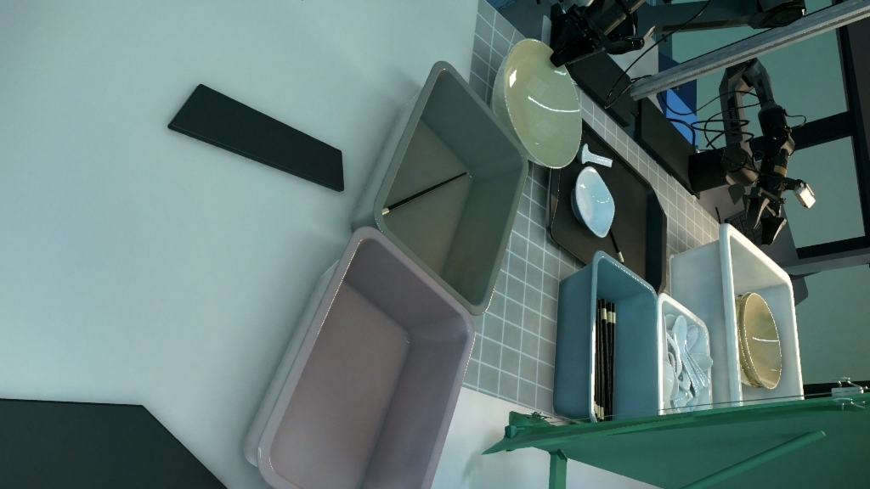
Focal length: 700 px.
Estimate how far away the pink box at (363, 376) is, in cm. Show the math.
Physical size ≈ 21.5 cm
Edge pixels: (289, 342), (452, 417)
Size in the image = √((452 - 289)² + (417 - 342)²) = 179 px
Distance from the camera = focal length · physical size / size in the image = 700 · 21.5 / 179 = 84.1 cm
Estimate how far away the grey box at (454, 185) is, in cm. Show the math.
Physical size ≈ 22.0 cm
Edge pixels: (381, 153), (516, 213)
Size in the image = √((516 - 381)² + (213 - 153)²) = 148 px
Distance from the camera = focal length · physical size / size in the image = 700 · 22.0 / 148 = 104.1 cm
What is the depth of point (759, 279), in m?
1.722
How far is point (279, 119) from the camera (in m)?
0.859
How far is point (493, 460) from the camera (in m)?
1.023
